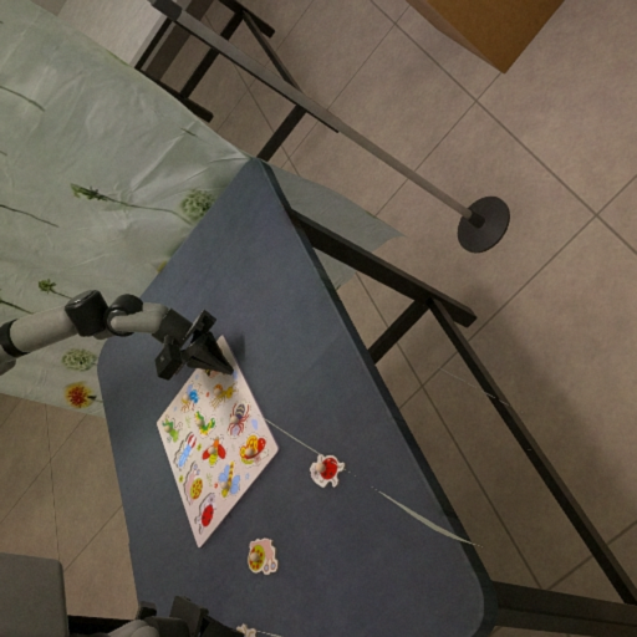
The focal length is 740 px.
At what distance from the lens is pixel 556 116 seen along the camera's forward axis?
1911 millimetres

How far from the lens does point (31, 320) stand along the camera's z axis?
1249mm

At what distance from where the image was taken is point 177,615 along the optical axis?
0.970 meters

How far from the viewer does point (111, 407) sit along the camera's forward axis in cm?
155.0

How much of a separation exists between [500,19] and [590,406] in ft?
3.493

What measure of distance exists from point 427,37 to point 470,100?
1.236 feet

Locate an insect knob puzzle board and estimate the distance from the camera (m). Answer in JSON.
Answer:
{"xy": [197, 493], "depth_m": 1.226}

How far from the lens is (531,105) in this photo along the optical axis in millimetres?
1986

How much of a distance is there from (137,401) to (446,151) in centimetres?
119.9

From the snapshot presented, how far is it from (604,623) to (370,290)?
1289 millimetres

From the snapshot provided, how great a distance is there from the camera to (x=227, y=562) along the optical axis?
1120 mm

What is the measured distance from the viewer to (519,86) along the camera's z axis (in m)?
2.041

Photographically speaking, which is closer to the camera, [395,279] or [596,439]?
[596,439]

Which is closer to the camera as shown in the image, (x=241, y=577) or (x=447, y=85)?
(x=241, y=577)

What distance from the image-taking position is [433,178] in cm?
217.1

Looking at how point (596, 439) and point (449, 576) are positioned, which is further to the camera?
point (596, 439)

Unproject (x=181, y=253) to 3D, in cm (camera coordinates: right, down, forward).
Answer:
(-28.6, -13.6, 154.8)

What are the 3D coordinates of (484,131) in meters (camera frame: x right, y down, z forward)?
(0.464, -0.523, 2.082)
